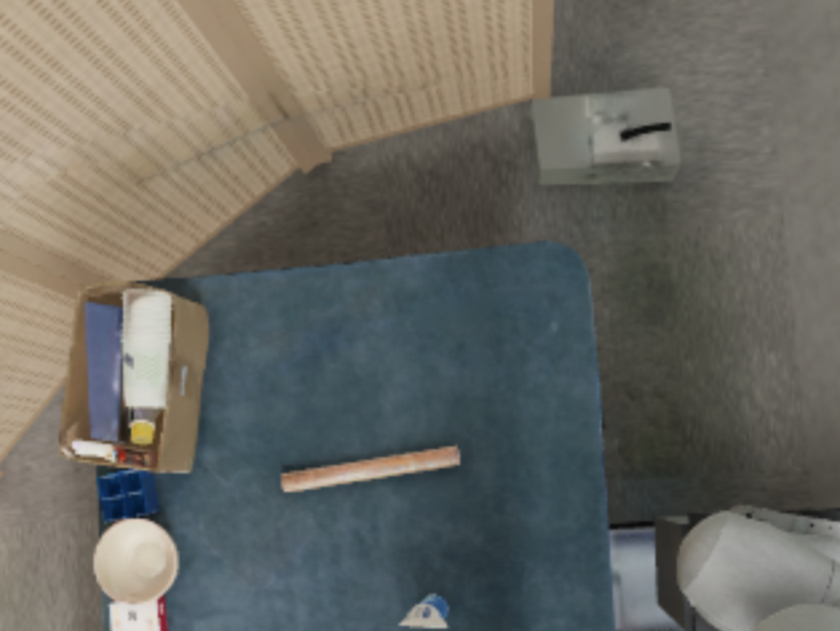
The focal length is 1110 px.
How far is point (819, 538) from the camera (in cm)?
135.2
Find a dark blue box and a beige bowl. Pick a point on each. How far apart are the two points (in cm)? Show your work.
Dark blue box: at (111, 399), depth ≈ 143.6 cm
Beige bowl: at (148, 570), depth ≈ 155.9 cm
Gap in the image plane ≈ 23.9 cm
Depth gap = 155.9 - 143.6 = 12.3 cm
Total distance = sqrt(gap in the image plane^2 + depth gap^2) = sqrt(23.9^2 + 12.3^2) = 26.9 cm
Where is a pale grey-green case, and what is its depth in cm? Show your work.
Position in the image: (624, 143)
Opposite edges: (533, 140), (676, 134)
Apparent size = sqrt((676 - 533)^2 + (140 - 134)^2) = 143 px
Physical size ≈ 27.2 cm
Depth = focal length * physical size / apparent size = 1110 * 27.2 / 143 = 211.1 cm
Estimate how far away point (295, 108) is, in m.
2.01
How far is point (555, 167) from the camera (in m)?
2.15
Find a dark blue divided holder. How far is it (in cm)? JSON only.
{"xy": [116, 490], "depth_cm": 155.5}
